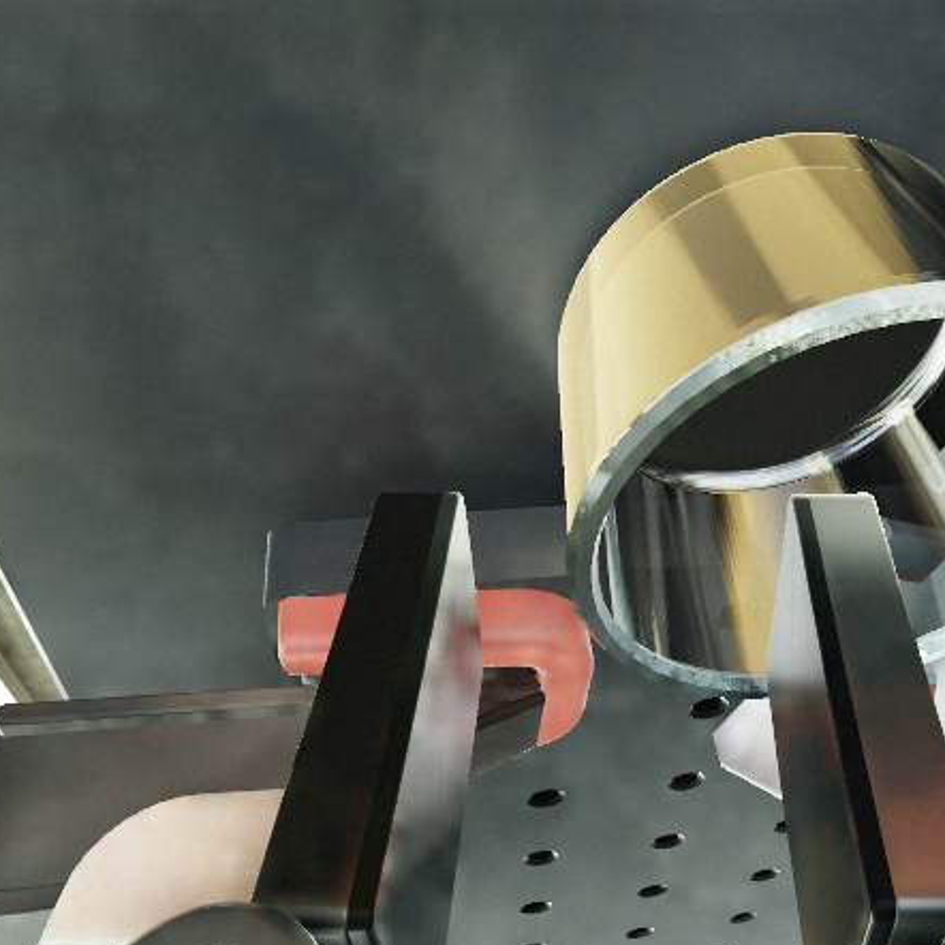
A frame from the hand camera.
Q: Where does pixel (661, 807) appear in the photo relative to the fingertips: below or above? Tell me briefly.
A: Pixel (661, 807) appears below the fingertips in the photo.
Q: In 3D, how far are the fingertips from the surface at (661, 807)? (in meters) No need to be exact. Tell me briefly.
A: From the fingertips, the distance to the surface at (661, 807) comes to 0.11 m.
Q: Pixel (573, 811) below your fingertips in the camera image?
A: Yes.
